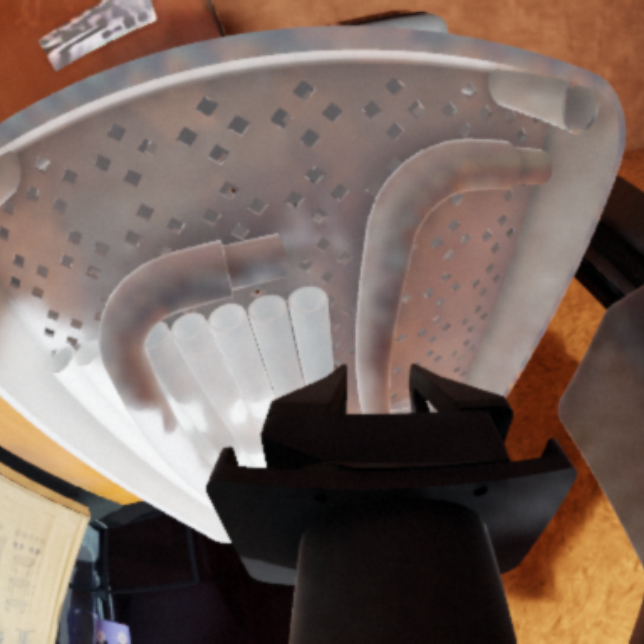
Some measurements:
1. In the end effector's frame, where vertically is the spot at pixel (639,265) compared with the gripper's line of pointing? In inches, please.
up: 2.0 in
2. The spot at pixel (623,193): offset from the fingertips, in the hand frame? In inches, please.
right: 11.4 in, up: 4.6 in, forward: 6.5 in
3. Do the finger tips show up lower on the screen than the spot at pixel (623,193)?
yes
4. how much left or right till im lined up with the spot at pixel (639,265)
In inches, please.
right: 9.8 in
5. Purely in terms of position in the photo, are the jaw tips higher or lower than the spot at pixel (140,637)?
higher
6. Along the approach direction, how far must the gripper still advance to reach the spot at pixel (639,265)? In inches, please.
~3.2 in
